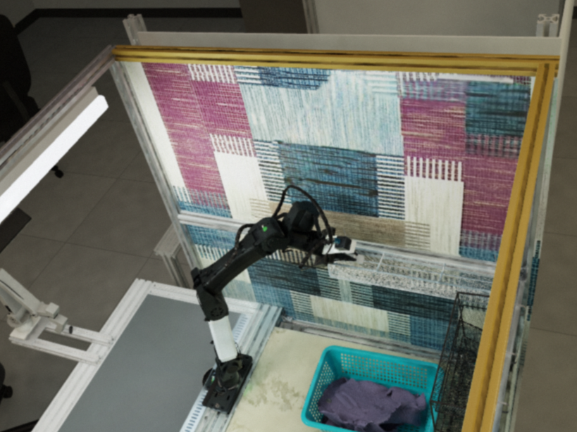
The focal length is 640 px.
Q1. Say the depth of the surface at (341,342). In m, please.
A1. 2.00

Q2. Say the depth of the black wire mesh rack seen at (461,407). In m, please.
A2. 1.38

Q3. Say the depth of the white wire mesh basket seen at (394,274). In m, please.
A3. 1.66

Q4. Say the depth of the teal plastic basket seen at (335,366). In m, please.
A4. 1.89

